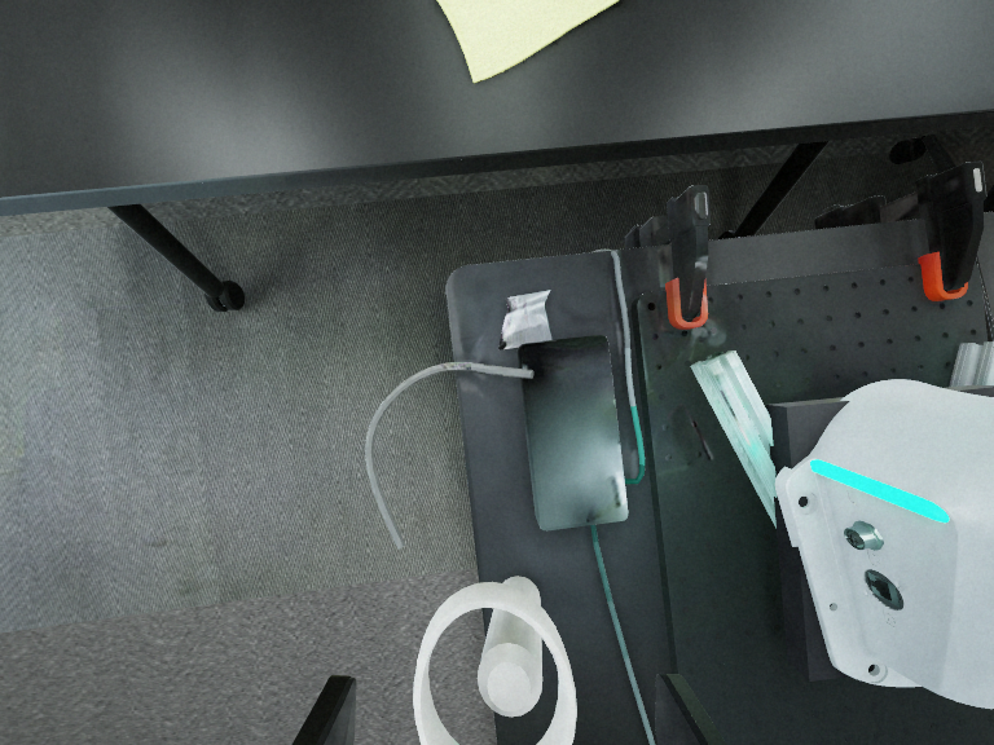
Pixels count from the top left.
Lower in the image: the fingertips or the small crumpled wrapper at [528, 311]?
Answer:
the fingertips
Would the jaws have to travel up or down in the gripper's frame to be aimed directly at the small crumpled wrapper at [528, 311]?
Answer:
up
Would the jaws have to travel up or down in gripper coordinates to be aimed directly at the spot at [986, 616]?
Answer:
down
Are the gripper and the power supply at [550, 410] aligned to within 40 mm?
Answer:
no
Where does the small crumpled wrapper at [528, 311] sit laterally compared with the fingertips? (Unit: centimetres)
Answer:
2.5 cm right
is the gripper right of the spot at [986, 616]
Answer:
no
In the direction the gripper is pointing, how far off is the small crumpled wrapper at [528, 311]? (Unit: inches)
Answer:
7.4 in
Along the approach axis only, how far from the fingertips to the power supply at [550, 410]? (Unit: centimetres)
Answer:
17.2 cm
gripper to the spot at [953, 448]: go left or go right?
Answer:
right
